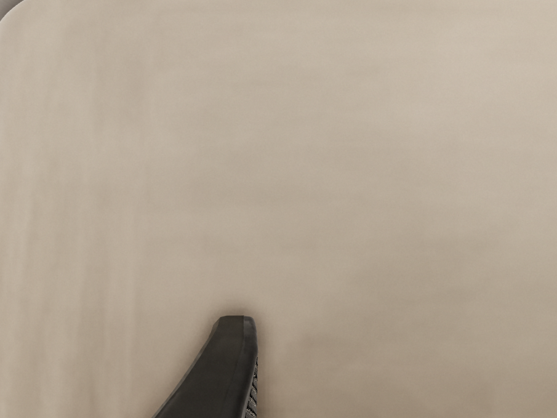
viewer distance to the point at (200, 220) = 137 mm.
viewer distance to the point at (52, 305) = 135 mm.
the point at (549, 267) distance from viewpoint = 137 mm.
the point at (262, 283) depth estimate = 134 mm.
the point at (314, 112) depth value = 146 mm.
